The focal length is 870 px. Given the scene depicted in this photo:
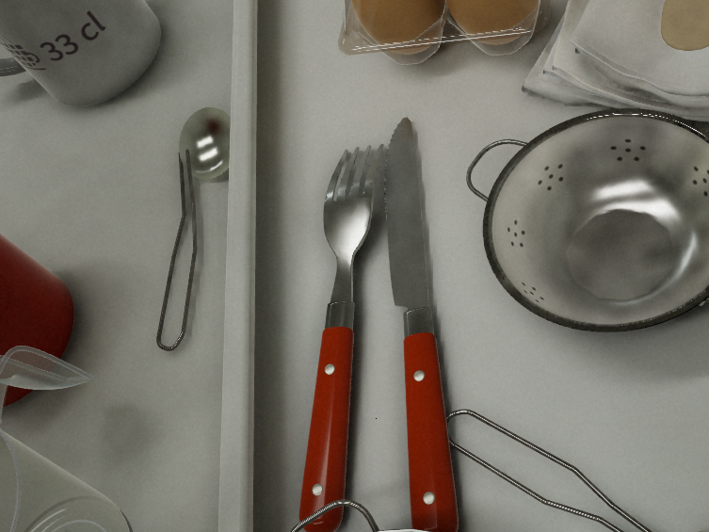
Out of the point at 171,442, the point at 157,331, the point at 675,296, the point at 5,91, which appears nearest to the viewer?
the point at 675,296

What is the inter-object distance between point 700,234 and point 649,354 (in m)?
0.05

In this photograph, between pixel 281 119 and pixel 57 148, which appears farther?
pixel 57 148

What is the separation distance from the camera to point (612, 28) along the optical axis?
383 mm

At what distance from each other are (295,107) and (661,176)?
0.20 metres

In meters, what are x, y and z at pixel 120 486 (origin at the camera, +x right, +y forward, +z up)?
(-0.103, 0.387, -0.097)

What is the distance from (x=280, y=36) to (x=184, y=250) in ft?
0.48

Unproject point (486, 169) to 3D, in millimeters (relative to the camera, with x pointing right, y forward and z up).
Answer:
(62, 407, 45)

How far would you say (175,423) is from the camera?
39.2 centimetres

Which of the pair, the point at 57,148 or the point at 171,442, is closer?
the point at 171,442

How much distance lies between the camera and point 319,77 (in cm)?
47.6

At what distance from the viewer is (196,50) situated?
516 millimetres

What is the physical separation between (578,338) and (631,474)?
5.8 centimetres

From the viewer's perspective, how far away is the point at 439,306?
14.96 inches

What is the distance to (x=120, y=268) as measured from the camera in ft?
1.48

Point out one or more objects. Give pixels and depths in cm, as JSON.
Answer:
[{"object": "small silver colander", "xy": [617, 232], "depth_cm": 35.9}, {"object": "fork", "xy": [327, 410], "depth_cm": 36.0}, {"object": "white mug", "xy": [77, 38], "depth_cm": 48.3}, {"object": "knife", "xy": [441, 519], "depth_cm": 32.2}, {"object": "small silver spoon", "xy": [214, 159], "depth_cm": 46.5}]

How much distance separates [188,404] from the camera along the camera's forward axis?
39.5 centimetres

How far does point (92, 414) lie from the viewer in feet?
1.35
